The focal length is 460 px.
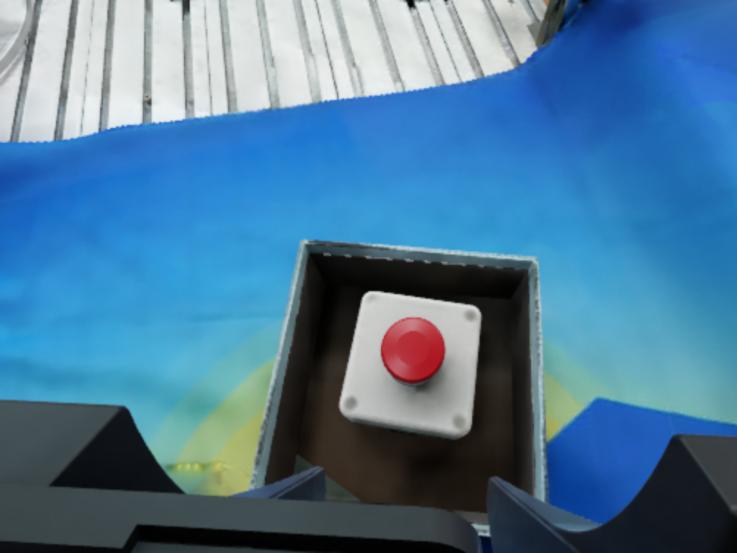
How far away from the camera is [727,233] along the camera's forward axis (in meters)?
0.29

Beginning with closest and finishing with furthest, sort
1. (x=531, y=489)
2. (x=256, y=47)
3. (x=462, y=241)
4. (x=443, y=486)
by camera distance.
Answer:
(x=531, y=489)
(x=443, y=486)
(x=462, y=241)
(x=256, y=47)

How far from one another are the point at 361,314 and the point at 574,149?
24.6 centimetres

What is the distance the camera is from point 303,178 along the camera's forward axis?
395mm

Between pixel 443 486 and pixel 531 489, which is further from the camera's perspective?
pixel 443 486

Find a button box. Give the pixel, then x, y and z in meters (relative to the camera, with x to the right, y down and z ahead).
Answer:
(393, 334), at (0.014, 0.029, 0.235)

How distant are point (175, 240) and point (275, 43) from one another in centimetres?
23.4

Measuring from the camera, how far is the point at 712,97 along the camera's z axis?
299 mm

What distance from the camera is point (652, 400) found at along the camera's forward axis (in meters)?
0.31

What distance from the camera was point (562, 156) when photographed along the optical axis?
1.233 feet

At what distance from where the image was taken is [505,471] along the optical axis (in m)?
0.29

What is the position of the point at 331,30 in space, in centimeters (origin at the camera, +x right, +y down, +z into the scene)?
(-3.7, -26.0, 46.5)

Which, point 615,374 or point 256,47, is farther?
point 256,47

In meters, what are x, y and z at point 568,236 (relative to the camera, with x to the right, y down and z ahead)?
(0.161, -0.033, 0.354)

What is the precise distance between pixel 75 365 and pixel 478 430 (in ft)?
0.94

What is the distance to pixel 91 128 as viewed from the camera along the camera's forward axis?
439 mm

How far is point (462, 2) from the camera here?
0.47 m

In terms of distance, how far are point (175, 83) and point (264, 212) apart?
0.18m
